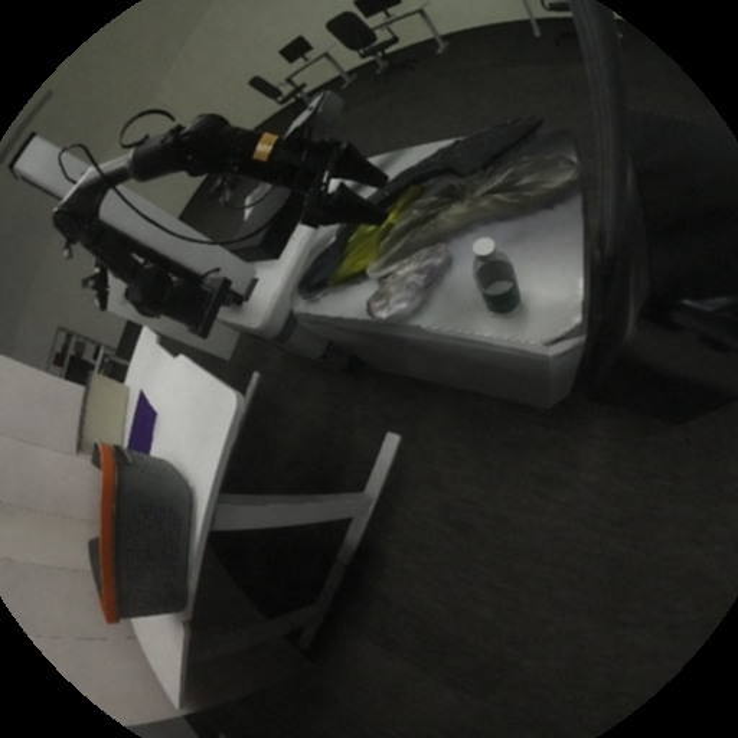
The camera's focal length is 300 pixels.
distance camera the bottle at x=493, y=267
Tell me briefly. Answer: Around 35.3 cm.
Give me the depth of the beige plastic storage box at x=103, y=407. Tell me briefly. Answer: Depth: 88.9 cm.
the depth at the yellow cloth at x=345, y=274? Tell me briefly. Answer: Around 65.6 cm.
